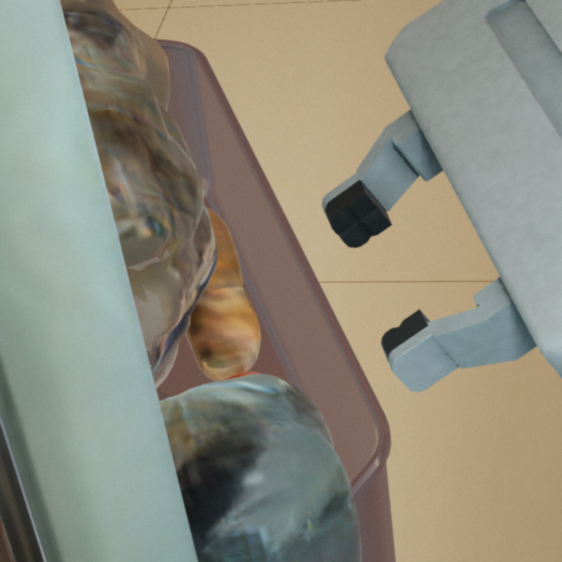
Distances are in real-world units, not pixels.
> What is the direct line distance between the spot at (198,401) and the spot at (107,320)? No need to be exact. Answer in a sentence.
The spot at (198,401) and the spot at (107,320) sit about 4in from each other.
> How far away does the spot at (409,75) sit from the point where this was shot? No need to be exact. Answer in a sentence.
From the lens, the spot at (409,75) is about 27in away.
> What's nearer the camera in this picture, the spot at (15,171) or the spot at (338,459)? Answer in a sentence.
Between the spot at (15,171) and the spot at (338,459), the one that comes first in depth is the spot at (15,171).
